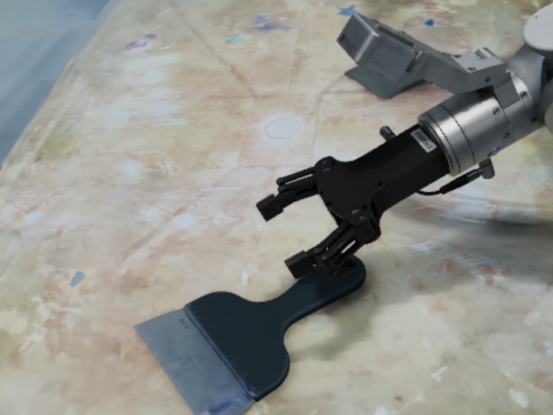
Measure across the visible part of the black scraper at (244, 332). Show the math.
Real size: about 23.3 cm
Edges: (173, 382), (357, 256)
Apparent size = sqrt((357 - 173)^2 + (382 - 256)^2) = 223 px
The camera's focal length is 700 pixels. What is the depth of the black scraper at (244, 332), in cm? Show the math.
Depth = focal length * real size / apparent size = 700 * 23.3 / 223 = 73.1 cm
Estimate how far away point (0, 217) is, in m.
0.919
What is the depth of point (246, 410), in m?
0.637
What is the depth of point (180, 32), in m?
1.253
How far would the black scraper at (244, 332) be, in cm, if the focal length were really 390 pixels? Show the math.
Depth = focal length * real size / apparent size = 390 * 23.3 / 223 = 40.7 cm
